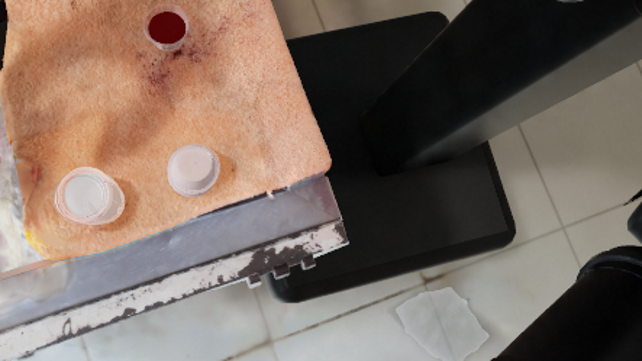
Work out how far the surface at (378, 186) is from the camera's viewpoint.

1.48 metres

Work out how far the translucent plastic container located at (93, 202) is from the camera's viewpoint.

0.56 metres

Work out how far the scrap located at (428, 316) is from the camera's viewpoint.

1.65 metres

